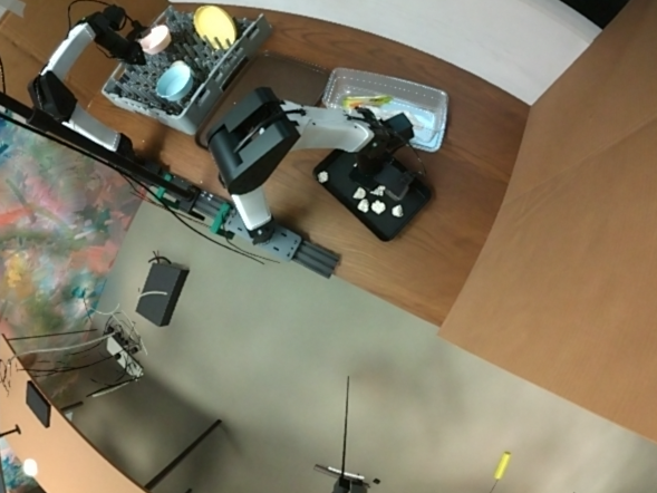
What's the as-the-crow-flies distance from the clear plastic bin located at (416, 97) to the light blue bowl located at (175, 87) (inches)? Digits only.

28.6

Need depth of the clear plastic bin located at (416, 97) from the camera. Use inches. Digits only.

29.8

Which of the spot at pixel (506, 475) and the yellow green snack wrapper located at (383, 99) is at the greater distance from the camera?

spot at pixel (506, 475)

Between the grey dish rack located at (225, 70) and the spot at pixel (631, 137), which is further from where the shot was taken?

grey dish rack located at (225, 70)

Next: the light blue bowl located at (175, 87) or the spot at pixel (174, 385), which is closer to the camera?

light blue bowl located at (175, 87)

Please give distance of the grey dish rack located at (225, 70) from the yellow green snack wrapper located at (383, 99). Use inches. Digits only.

19.6

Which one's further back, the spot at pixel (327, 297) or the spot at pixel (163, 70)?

spot at pixel (327, 297)

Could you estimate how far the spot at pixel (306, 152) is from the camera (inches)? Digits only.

32.1

